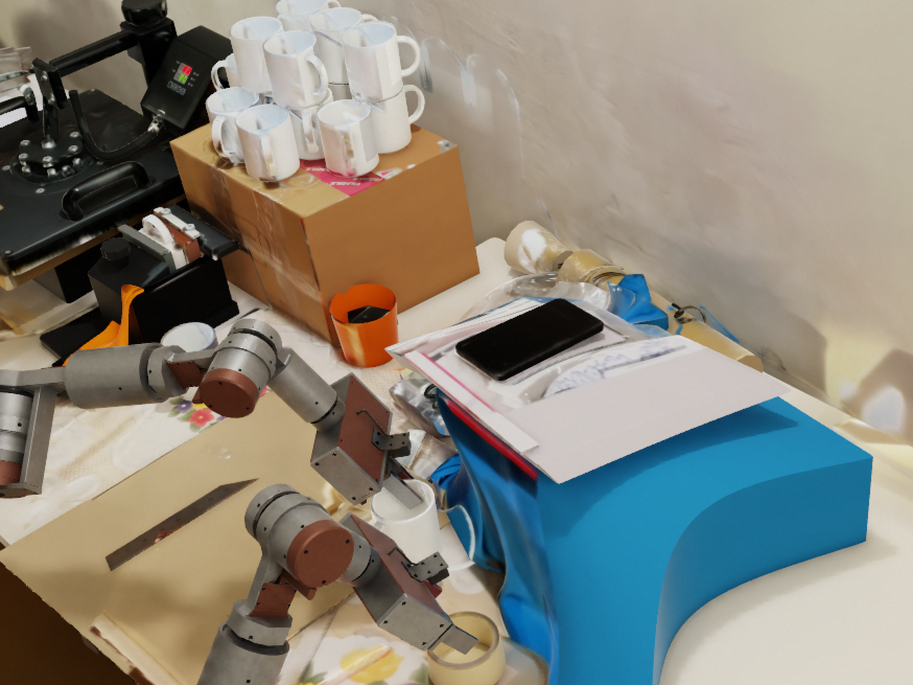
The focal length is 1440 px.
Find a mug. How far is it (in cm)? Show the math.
Location: (286, 72)
Edges: (288, 31), (304, 107)
Size in the image = sqrt((304 - 288)^2 + (107 - 31)^2) = 78 px
Actual size: about 12.1 cm
Depth = focal length * actual size / size in the image = 1440 * 12.1 / 78 = 223.4 cm
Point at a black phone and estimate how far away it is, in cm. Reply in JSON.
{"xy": [535, 345], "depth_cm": 186.8}
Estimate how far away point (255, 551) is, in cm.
194.7
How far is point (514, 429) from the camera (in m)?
1.76
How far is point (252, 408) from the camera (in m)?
1.65
